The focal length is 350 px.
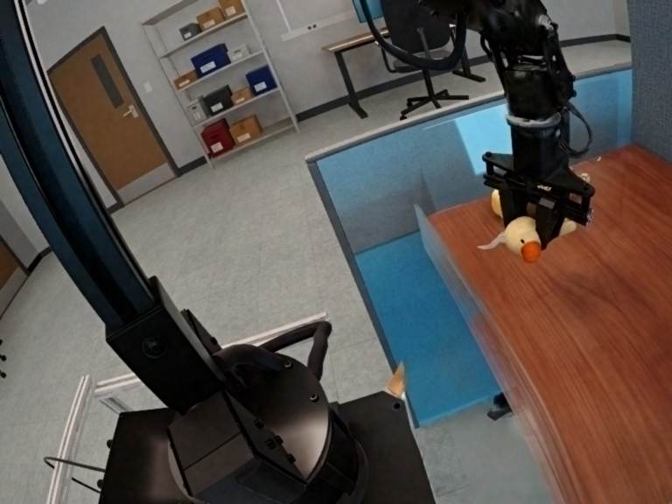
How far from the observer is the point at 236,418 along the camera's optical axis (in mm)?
115

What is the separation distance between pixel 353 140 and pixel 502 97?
0.258 m

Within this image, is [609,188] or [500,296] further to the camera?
[609,188]

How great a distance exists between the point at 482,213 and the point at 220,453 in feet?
1.290

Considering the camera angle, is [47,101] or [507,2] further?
[507,2]

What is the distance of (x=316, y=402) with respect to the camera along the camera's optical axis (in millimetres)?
163

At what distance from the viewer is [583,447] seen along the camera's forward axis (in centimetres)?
17.5

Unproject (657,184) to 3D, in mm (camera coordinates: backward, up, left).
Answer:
(-321, 91, -433)

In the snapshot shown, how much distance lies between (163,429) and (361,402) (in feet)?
0.514

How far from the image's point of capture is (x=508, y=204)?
251 mm

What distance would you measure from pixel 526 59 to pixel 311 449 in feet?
0.827

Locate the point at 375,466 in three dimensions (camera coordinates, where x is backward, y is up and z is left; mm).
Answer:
(-216, -154, -29)

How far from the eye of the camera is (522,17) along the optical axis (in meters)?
0.140

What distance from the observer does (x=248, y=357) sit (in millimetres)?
172

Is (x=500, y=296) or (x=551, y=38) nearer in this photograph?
(x=551, y=38)

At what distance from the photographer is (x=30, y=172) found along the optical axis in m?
0.069

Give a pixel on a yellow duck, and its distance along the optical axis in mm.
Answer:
[527, 236], 239 mm

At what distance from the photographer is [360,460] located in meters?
0.213
